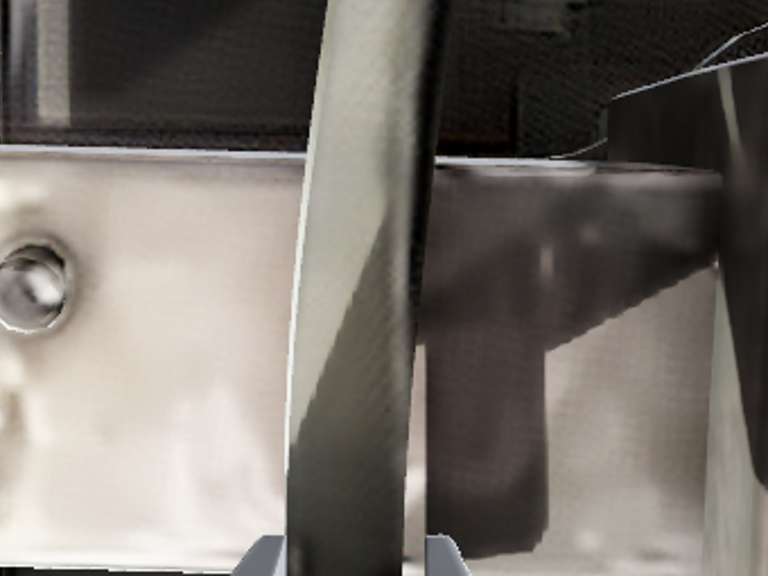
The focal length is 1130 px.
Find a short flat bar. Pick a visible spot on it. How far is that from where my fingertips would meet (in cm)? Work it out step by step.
Where the fingertips would meet: pixel (357, 570), depth: about 13.7 cm
Short flat bar: pixel (367, 177), depth: about 13.1 cm
Ahead = object depth - fingertip depth = 13.1 - 13.7 = -0.6 cm
Right of the fingertips: about 0.1 cm
Down from the fingertips: about -4.7 cm
Distance = sqrt(ahead^2 + right^2 + down^2) = sqrt((-0.6)^2 + 0.1^2 + (-4.7)^2) = 4.7 cm
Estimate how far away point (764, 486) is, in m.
0.14
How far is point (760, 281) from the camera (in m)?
0.14
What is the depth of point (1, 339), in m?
0.15
